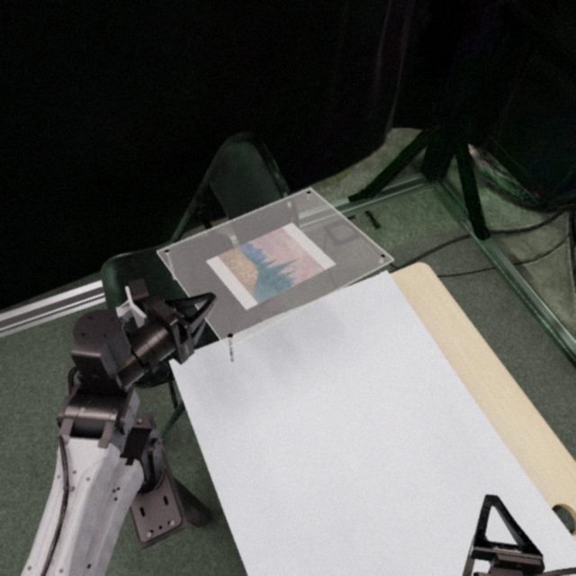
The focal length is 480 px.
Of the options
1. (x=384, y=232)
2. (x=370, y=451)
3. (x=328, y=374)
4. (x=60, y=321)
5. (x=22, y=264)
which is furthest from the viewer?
(x=384, y=232)

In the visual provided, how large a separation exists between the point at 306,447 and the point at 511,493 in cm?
35.5

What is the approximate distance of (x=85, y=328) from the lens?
0.594 m

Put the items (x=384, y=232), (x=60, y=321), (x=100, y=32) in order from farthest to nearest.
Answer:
(x=384, y=232) → (x=60, y=321) → (x=100, y=32)

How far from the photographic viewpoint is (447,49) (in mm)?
1740

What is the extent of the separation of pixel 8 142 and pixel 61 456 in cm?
96.3

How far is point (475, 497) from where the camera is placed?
31.92 inches

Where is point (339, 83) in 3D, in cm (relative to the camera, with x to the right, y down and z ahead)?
(16.5, -65.5, 153.4)

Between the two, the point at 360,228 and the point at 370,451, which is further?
the point at 360,228

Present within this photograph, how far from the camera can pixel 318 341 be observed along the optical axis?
96.1 centimetres

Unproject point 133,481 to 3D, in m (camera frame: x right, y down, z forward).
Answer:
(-0.221, 0.277, 0.686)

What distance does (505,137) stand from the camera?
193.3cm

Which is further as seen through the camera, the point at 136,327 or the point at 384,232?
the point at 384,232

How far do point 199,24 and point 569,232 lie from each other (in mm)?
1560

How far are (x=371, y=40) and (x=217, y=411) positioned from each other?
3.938ft

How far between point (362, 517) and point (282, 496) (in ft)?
0.448

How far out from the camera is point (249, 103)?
141.7 cm

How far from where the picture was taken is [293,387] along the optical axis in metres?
0.911

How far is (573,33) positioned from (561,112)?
0.248m

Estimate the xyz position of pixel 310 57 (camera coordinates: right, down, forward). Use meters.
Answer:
(0.067, -0.673, 1.399)

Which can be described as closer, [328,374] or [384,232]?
[328,374]

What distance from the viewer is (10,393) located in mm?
1558

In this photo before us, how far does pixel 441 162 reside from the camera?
1.917 meters
